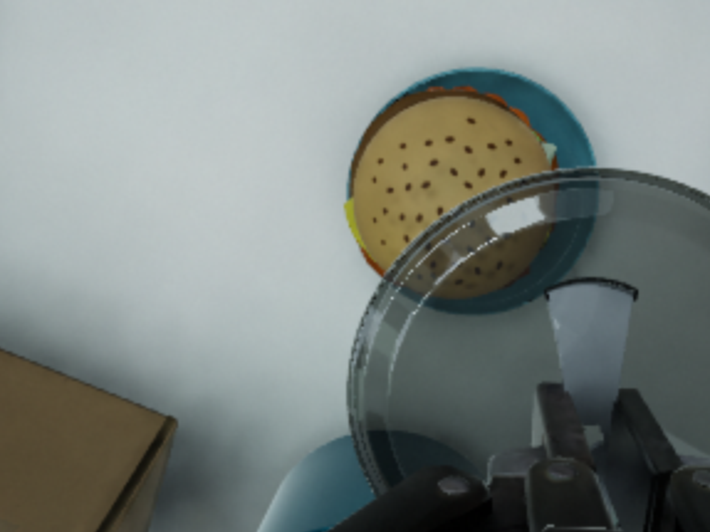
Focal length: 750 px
Are the camera and the surface at x=315, y=184 separated by more than 100 millimetres? Answer yes or no. Yes
What depth would a depth sensor at the camera report for the surface at x=555, y=43? 278 millimetres
How far back from the lens is the surface at x=117, y=476? 250 millimetres
Along the viewing direction, how far away is the surface at x=708, y=80? 274 millimetres
What's the camera's distance to the surface at x=189, y=342? 323 millimetres
which is deeper the surface at x=189, y=506 or the surface at x=476, y=50 The surface at x=189, y=506
